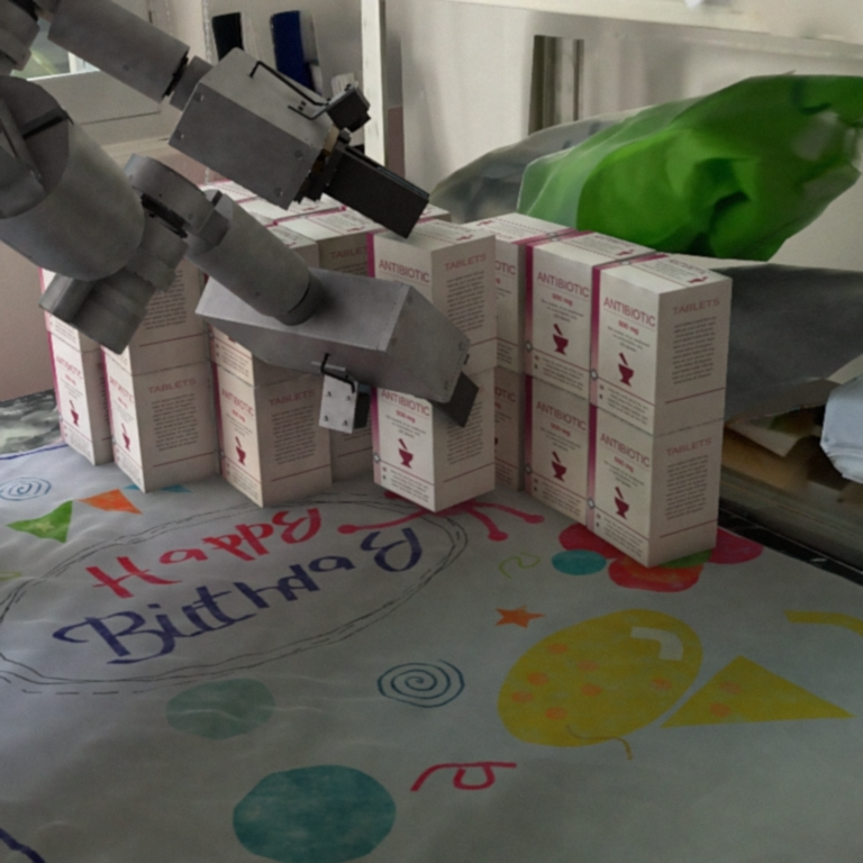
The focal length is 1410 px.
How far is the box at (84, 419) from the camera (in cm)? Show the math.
Actual size: about 9.2 cm
Edges: (75, 349), (91, 462)
Apparent size = sqrt((91 - 75)^2 + (462 - 349)^2) = 114 px
Distance = focal length * actual size / apparent size = 1410 * 9.2 / 114 = 113.8 cm
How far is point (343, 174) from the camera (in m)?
0.920
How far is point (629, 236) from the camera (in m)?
1.063
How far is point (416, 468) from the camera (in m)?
0.987
